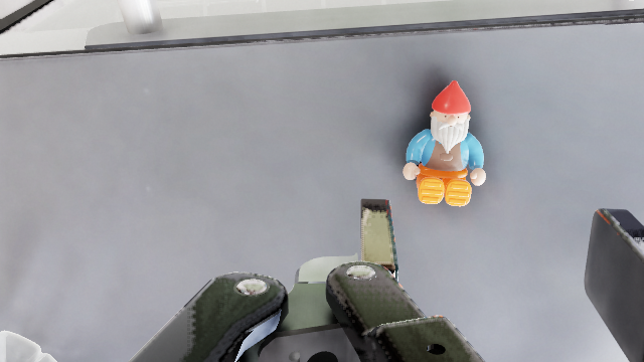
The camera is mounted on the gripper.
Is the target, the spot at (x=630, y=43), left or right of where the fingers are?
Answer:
right
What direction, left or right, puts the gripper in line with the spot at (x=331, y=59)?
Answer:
left
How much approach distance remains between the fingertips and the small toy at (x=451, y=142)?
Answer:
1.9 inches
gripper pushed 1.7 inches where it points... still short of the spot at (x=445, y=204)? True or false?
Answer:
true
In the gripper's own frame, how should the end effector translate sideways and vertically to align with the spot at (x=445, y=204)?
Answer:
0.1 inches left and 0.6 inches down
